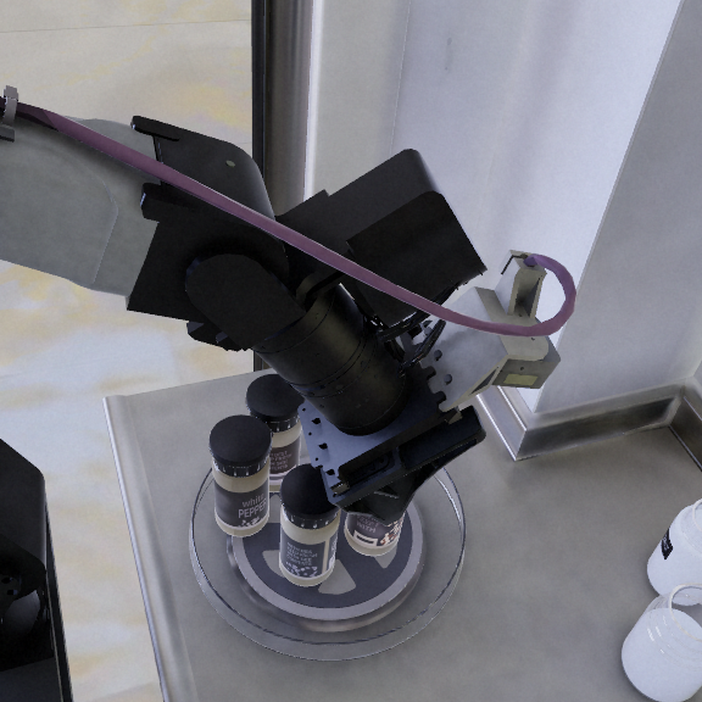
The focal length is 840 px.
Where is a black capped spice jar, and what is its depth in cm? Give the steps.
Pixel: (297, 551)
Edges: (280, 544), (334, 549)
Apparent size = √((334 − 280)² + (549 − 544)²) = 54 px
True size ≈ 3.8 cm
Distance = focal length × true size / apparent size = 840 × 3.8 / 54 = 59.1 cm
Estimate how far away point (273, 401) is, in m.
0.604
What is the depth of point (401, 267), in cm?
40.4
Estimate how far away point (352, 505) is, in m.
0.520
